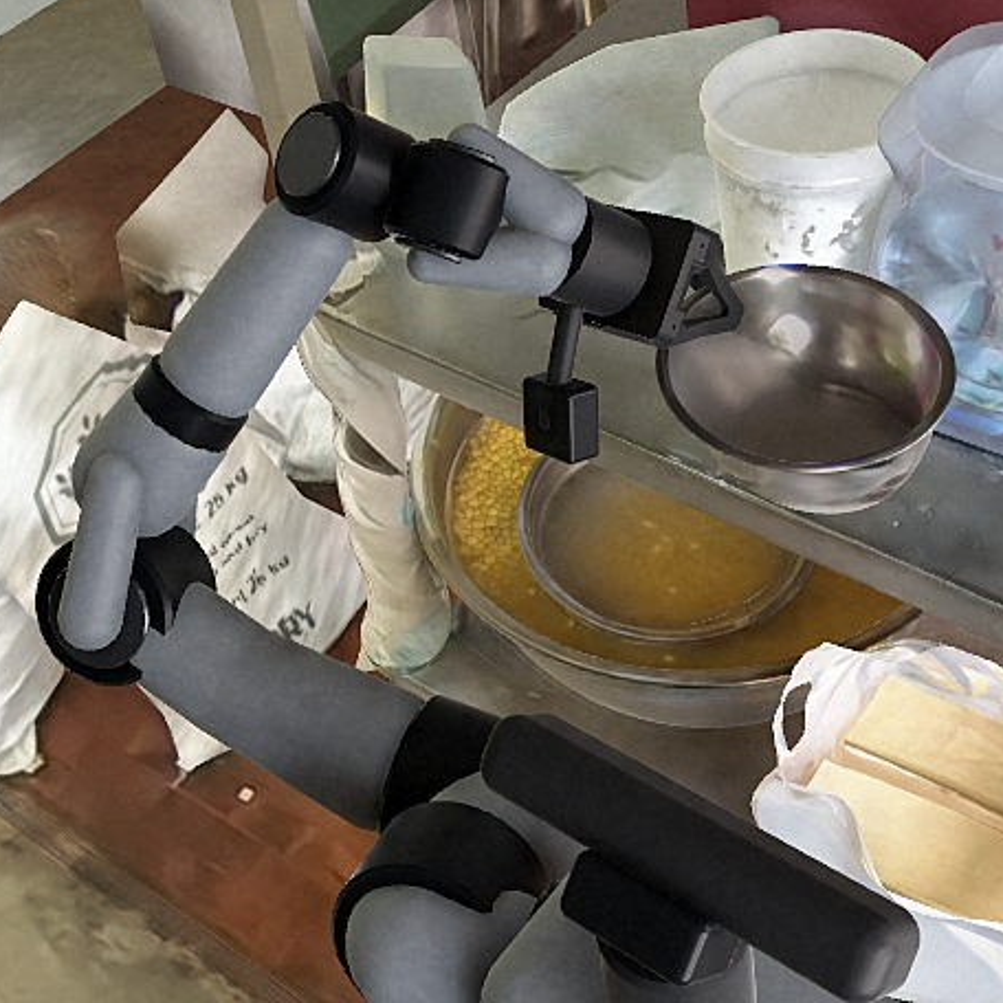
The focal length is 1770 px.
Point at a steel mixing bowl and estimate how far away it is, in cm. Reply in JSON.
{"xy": [795, 375], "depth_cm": 104.4}
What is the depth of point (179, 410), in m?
0.97
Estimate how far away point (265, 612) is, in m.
2.40
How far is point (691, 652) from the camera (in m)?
1.44
